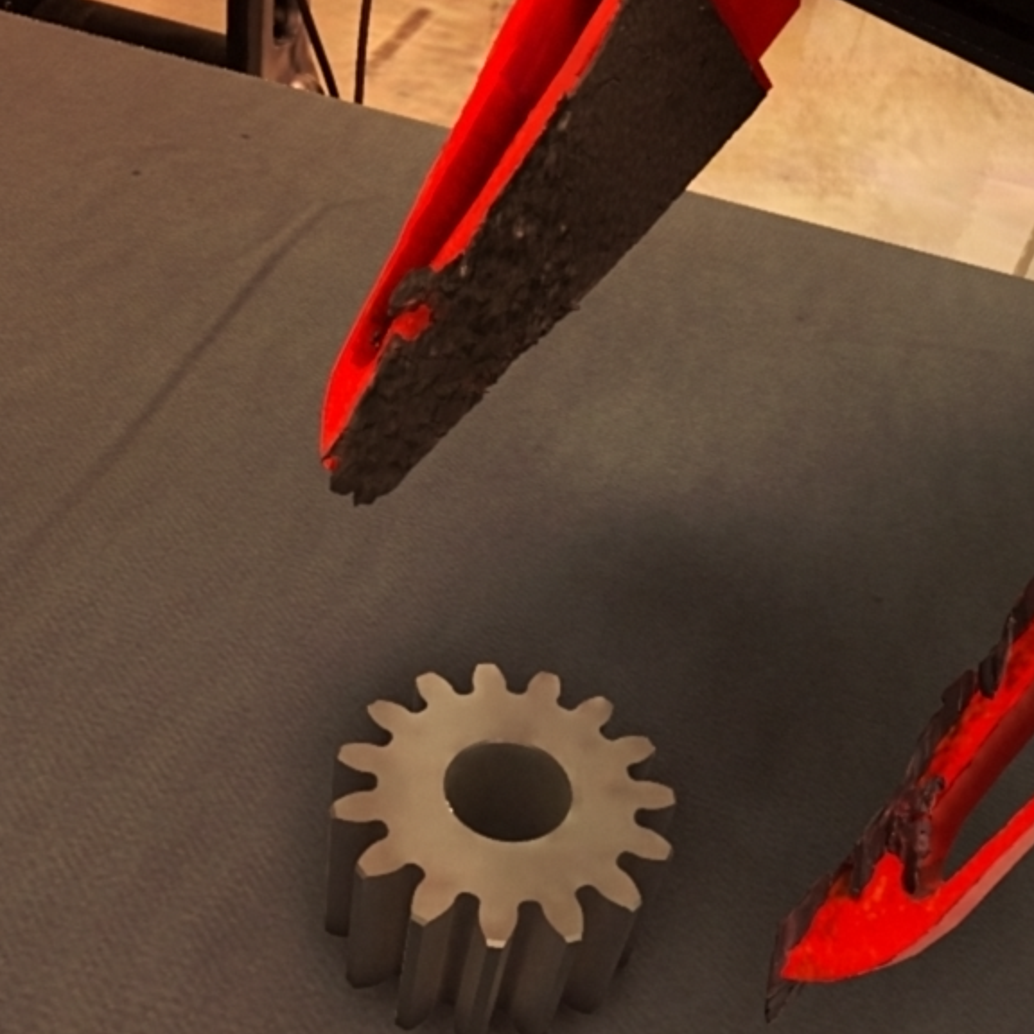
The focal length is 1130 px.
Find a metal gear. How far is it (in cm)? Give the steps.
Location: (546, 885)
Opposite edges: (486, 1033), (511, 693)
Span in the image = √((511 - 486)² + (1033 - 693)²) = 341 px
Real span ≈ 4.2 cm
Distance from the camera = focal length · real span / span in the image = 1130 · 4.2 / 341 = 13.9 cm
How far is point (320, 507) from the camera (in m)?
0.206
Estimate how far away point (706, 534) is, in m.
0.222
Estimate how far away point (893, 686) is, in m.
0.200
